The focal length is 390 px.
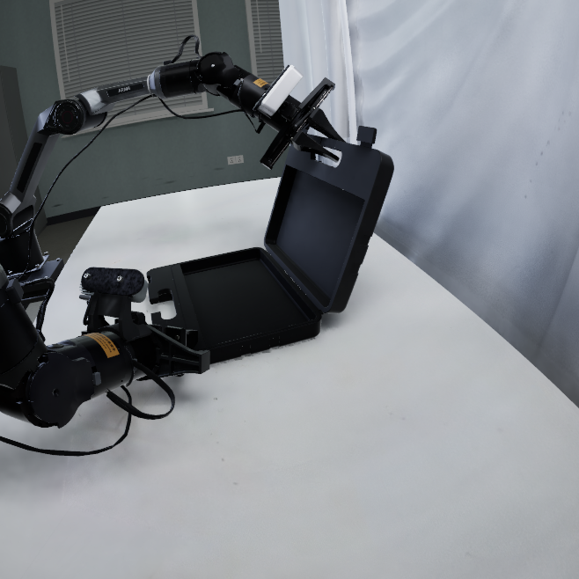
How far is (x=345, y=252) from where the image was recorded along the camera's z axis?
512mm

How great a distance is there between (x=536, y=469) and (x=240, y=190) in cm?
111.1

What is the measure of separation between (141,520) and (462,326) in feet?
1.518

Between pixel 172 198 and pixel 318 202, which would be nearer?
pixel 318 202

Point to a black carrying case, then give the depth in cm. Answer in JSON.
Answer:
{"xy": [323, 241], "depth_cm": 56.6}

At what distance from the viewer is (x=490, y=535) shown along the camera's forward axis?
249 mm

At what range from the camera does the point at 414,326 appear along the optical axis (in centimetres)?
51.9

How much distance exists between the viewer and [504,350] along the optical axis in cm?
45.6

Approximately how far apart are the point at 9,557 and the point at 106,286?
0.923 ft

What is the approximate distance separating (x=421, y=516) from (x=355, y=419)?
129mm

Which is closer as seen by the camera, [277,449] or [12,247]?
[277,449]

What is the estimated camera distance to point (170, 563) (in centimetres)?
24.5

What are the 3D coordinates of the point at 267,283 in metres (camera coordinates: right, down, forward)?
(-0.035, -0.009, 0.634)

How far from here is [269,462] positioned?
33.9cm

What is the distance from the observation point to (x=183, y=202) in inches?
44.62

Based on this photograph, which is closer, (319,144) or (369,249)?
(319,144)

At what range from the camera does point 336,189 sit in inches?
21.47

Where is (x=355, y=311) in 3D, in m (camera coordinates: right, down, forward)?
(0.096, 0.031, 0.562)
